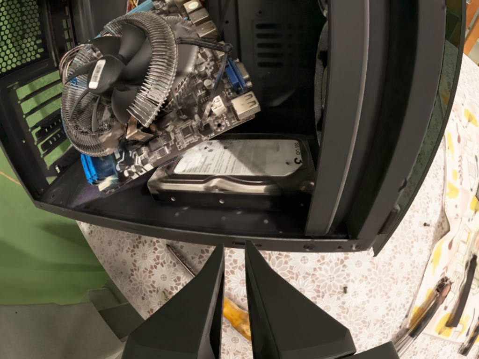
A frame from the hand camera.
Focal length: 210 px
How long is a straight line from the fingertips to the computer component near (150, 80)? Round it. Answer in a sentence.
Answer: I'd put it at 0.12m.
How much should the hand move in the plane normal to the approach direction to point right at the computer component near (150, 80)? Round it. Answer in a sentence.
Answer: Go 0.05m to the left and 0.09m up.
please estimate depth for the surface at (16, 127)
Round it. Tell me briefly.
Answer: Somewhere near 0.15m.
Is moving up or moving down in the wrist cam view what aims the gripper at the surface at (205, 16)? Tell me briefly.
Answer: Up, in the image.
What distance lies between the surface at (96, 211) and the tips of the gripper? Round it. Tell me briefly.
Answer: approx 0.15m
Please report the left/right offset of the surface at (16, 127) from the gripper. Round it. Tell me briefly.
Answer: 0.28m to the left.
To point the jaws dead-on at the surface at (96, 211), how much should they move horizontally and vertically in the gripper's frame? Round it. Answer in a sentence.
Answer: The gripper should go 0.14m to the left and 0.02m down.
